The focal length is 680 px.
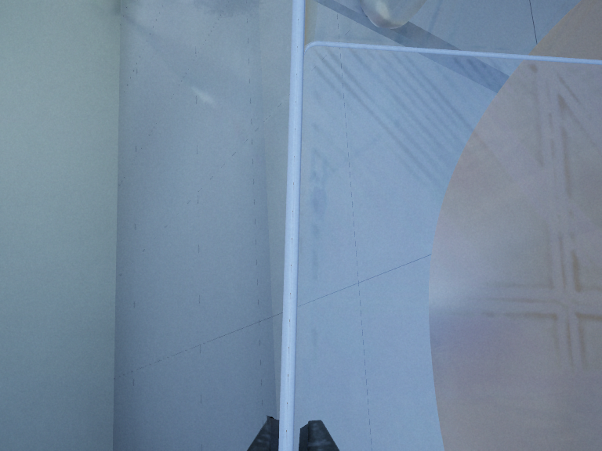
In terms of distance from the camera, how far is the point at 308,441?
0.407 feet

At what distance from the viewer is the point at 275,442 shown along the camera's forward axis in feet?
0.40

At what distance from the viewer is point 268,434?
128mm

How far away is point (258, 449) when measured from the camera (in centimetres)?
12.0

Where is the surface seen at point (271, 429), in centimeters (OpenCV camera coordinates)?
(-0.6, 3.9, 13.1)

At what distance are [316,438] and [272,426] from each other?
0.037 ft

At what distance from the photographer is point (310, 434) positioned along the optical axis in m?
0.13

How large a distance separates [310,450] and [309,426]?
0.02 meters

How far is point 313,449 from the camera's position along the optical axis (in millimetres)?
119

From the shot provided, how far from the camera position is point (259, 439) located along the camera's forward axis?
0.410 ft

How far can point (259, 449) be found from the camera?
0.392 feet

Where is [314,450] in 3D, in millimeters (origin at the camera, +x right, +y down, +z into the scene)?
(2, 39, 118)

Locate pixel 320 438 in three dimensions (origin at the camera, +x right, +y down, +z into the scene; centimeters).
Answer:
(0.4, 3.9, 12.6)

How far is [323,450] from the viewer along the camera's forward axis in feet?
0.39

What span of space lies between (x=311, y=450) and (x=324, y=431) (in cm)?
1.2
